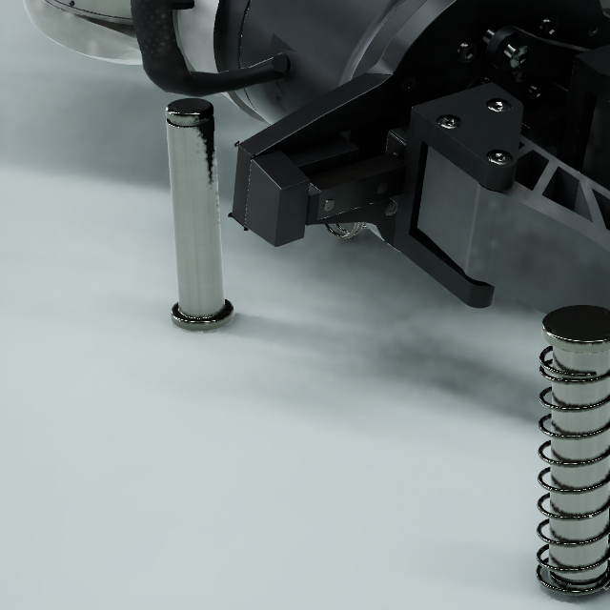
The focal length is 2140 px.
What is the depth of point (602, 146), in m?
0.516
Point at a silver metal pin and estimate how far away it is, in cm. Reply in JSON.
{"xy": [210, 306], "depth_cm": 54.3}
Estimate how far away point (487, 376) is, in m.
0.517
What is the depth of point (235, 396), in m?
0.512
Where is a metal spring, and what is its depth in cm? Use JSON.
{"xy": [564, 571], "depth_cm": 42.7}
